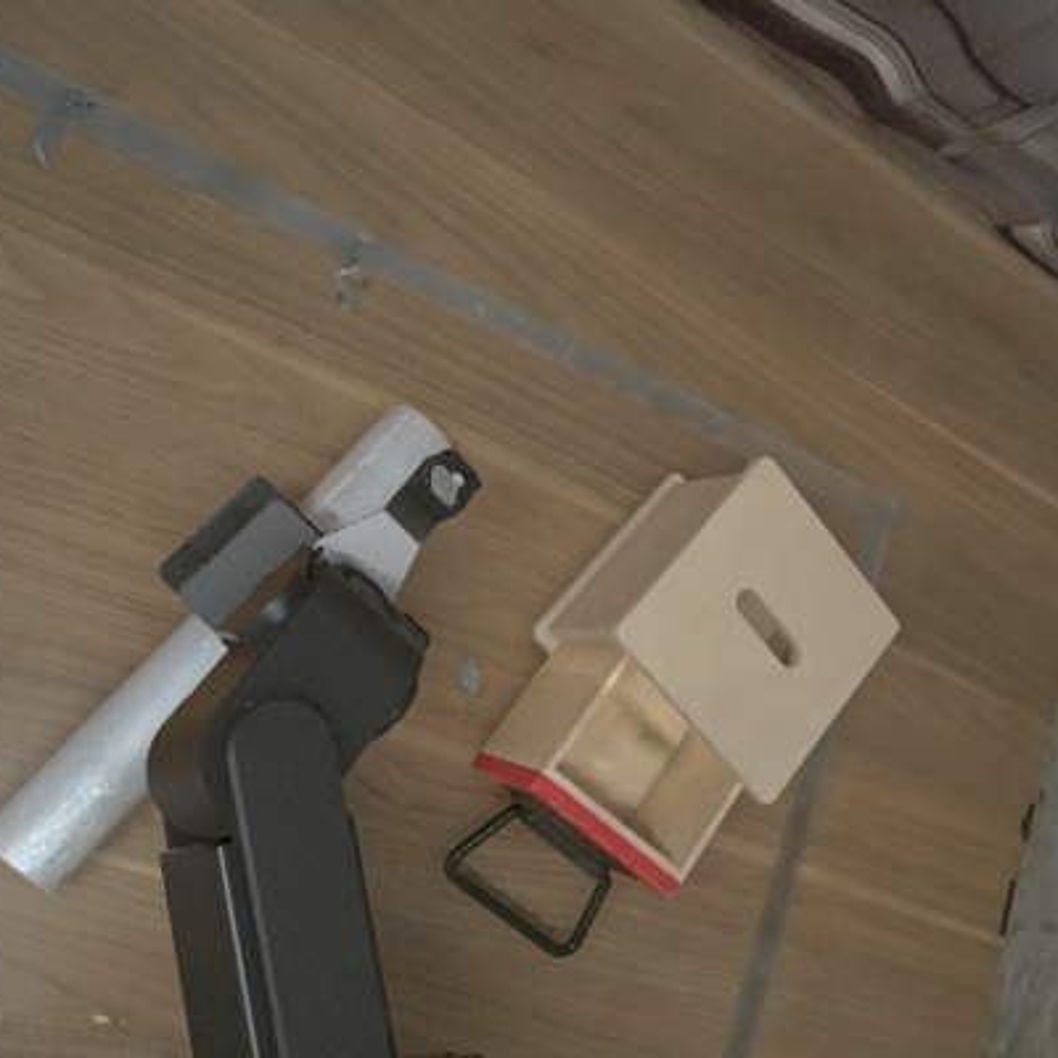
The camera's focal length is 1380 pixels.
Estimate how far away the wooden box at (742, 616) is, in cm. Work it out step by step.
Real size ≈ 18.1 cm
Edges: (619, 526), (849, 695)
Size in pixels = √((849 − 619)² + (695 − 526)²) = 285 px
Distance = focal length × real size ÷ size in pixels = 1380 × 18.1 ÷ 285 = 87.6 cm
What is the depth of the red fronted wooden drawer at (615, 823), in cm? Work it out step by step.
Real size ≈ 14.2 cm
Edges: (492, 733), (686, 875)
Size in pixels = √((686 − 492)² + (875 − 733)²) = 240 px
Distance = focal length × real size ÷ size in pixels = 1380 × 14.2 ÷ 240 = 81.7 cm
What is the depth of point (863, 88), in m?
0.995
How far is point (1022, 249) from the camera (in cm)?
110.7
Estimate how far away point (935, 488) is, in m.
1.049
